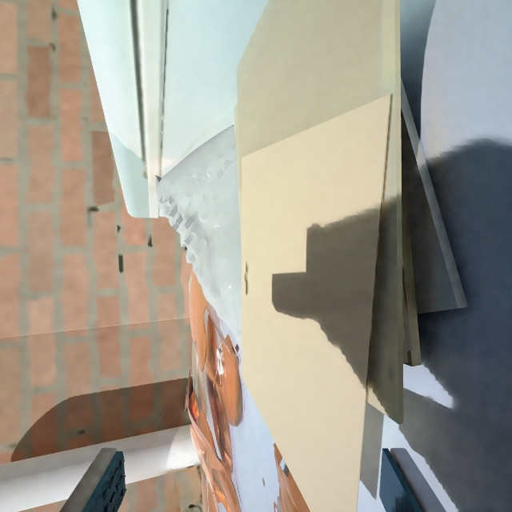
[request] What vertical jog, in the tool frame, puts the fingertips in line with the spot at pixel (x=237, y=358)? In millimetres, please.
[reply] Down by 96 millimetres
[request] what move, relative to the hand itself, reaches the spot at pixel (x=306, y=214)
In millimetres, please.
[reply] Right by 25 millimetres, up by 93 millimetres, forward by 51 millimetres
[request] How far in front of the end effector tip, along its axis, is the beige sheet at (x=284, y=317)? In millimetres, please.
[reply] ~73 millimetres
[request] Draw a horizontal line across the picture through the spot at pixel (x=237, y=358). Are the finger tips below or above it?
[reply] Below
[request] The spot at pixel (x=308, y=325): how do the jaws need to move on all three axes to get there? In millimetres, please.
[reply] Right by 27 millimetres, up by 39 millimetres, forward by 45 millimetres
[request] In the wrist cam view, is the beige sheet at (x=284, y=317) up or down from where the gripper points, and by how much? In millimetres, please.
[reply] Up by 33 millimetres
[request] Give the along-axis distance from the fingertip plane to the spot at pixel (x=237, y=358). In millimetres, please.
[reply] ~273 millimetres
